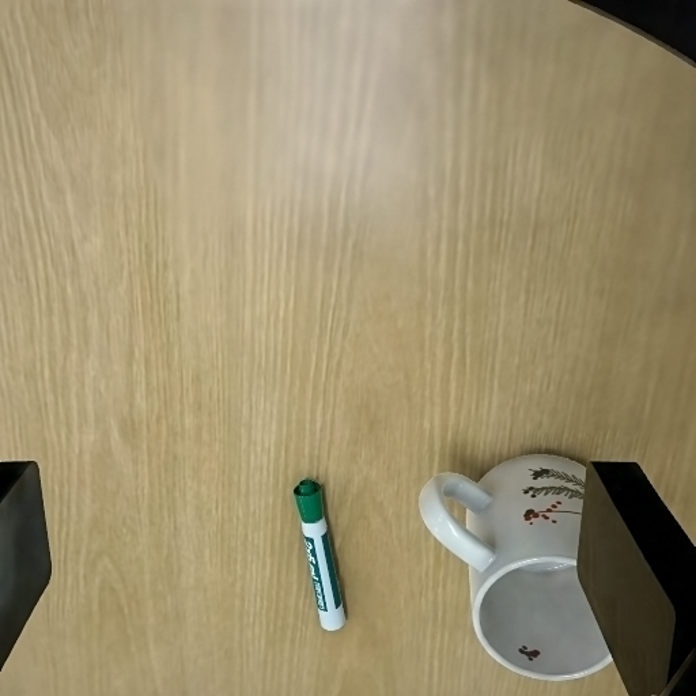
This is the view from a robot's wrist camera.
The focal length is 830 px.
For the fingers to line up with the spot at x=530, y=176, the hand should shift 10.9 cm right.
To line up with the spot at x=680, y=61, the gripper must shift right.
To grasp the spot at x=261, y=174, the jaws have to slide left.
